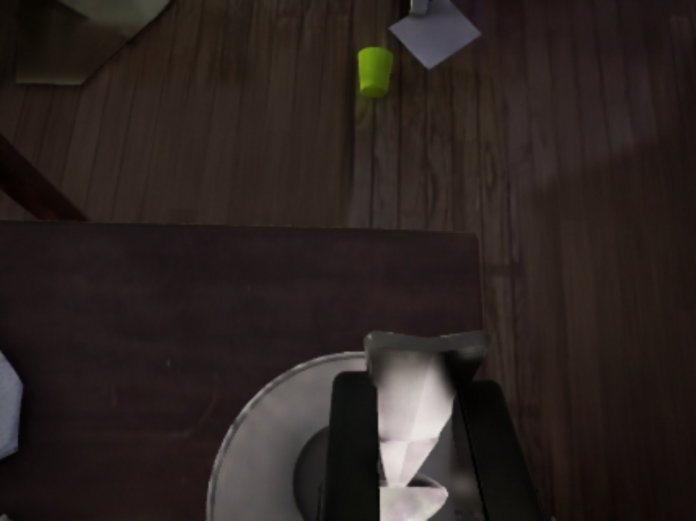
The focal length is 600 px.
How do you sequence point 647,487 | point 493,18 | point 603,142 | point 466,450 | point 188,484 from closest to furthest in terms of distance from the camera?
point 466,450 → point 188,484 → point 647,487 → point 603,142 → point 493,18

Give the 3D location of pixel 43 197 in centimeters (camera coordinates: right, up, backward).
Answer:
(-31.8, 6.5, -63.7)

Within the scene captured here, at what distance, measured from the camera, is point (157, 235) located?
415 mm

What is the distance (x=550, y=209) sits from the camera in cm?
124.2

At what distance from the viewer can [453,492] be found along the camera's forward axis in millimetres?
92

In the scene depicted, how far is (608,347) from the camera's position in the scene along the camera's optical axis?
3.791ft

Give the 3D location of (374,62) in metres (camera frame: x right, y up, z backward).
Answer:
(0.055, 0.417, -1.266)

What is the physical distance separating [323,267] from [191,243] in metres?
0.092

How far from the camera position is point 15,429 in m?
0.361

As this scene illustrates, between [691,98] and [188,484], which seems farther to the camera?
[691,98]

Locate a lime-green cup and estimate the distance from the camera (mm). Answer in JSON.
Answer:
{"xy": [372, 67], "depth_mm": 1266}

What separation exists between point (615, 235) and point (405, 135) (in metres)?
0.485

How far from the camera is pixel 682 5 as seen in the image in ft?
4.604

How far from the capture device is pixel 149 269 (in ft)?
1.335

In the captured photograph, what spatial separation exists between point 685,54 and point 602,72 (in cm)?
20.7

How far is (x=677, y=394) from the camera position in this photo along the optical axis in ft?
3.705

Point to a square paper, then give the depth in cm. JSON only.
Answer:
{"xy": [450, 26], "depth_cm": 137.4}

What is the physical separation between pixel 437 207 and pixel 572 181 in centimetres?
29.8

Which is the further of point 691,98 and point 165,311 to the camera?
point 691,98
